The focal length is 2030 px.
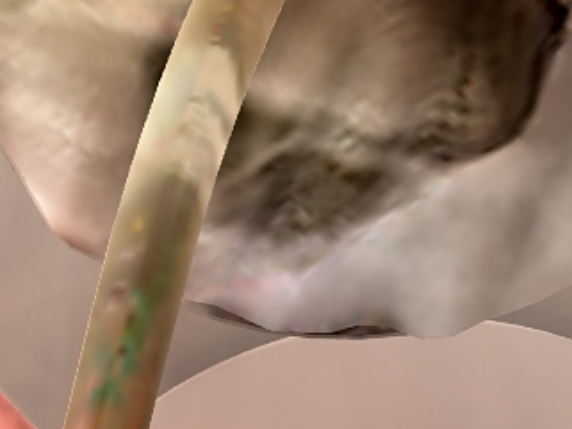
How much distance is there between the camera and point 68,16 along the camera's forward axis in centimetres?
19.3

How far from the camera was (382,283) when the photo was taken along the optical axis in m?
0.22

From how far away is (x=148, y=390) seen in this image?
151mm

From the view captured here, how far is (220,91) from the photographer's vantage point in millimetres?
172

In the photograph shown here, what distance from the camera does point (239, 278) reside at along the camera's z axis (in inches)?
8.47

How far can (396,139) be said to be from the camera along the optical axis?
20.6 cm

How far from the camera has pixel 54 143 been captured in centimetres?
19.9

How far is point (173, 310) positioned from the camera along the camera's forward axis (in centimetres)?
15.5
